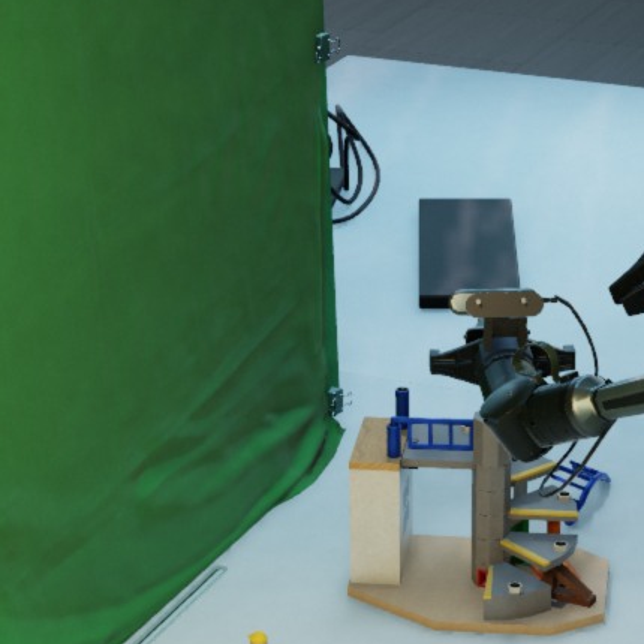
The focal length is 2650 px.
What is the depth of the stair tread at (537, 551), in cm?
285.8
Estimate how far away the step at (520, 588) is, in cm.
277.2
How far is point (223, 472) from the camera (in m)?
2.934
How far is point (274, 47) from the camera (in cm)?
294.4
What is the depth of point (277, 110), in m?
2.974
